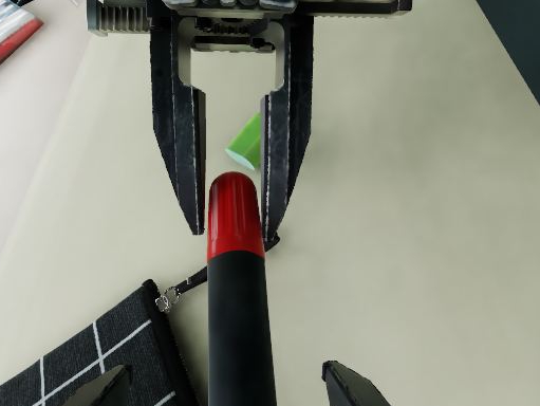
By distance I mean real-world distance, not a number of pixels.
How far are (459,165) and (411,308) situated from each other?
0.266 ft

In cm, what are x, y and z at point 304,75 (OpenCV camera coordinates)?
(1.0, -4.1, 12.2)

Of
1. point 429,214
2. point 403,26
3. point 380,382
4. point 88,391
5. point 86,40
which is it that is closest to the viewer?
point 88,391

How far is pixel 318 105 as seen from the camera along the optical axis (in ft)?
0.89

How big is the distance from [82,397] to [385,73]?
251 mm

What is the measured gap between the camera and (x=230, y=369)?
0.11m

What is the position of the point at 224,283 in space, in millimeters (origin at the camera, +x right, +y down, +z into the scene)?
(-15, 23, 117)

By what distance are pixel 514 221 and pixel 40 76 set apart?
20.33 inches

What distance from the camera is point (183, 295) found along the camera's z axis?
23.4 centimetres

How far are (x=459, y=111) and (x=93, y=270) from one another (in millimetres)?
257

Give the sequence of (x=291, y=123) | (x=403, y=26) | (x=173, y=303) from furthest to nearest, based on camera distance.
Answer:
(x=403, y=26), (x=173, y=303), (x=291, y=123)

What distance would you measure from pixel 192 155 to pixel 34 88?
17.57 inches

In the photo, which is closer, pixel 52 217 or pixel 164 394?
pixel 164 394

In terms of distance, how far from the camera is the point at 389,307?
193 millimetres

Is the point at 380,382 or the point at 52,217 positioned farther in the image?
the point at 52,217

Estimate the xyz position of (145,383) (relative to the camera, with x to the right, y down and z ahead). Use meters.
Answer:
(-0.064, 0.089, 0.197)

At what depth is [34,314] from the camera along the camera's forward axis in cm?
26.7

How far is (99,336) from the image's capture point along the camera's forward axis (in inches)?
8.70

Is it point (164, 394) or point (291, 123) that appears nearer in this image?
point (291, 123)

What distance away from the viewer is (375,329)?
0.19 metres

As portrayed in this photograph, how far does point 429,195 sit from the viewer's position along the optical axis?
0.21 m

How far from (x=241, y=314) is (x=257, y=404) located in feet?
0.07

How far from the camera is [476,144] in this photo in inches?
8.56
